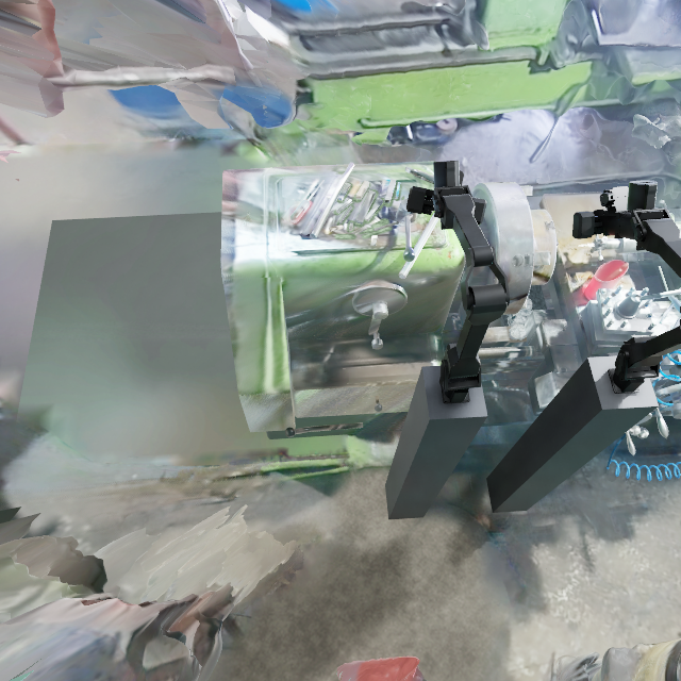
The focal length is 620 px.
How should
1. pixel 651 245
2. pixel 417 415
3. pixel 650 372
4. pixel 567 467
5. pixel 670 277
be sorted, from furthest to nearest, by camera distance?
1. pixel 670 277
2. pixel 567 467
3. pixel 417 415
4. pixel 650 372
5. pixel 651 245

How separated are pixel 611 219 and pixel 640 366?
1.141 ft

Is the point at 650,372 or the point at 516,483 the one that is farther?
the point at 516,483

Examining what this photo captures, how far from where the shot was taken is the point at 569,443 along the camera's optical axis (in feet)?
5.680

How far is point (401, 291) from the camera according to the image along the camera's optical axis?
5.781 ft

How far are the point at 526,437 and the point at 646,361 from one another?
708mm

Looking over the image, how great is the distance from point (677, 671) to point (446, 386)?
93.0 cm

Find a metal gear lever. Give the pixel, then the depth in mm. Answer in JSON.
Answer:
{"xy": [402, 213], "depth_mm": 1703}

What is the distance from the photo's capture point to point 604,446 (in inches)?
70.18

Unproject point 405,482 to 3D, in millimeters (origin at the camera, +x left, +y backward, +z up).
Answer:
(-209, -1989, -453)

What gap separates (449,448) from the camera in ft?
5.570

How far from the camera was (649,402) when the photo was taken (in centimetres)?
151.4

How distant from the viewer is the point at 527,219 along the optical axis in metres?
1.712

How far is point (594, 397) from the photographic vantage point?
1.543m

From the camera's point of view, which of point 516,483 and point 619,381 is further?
point 516,483

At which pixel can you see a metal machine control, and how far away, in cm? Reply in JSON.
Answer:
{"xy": [380, 295], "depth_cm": 176.2}

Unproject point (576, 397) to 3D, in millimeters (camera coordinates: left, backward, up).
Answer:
(-623, -1650, -151)

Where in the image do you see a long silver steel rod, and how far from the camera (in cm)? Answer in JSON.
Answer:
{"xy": [336, 189], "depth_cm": 176.1}

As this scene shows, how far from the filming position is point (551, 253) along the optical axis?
180.0cm

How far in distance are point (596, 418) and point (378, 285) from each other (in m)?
0.663
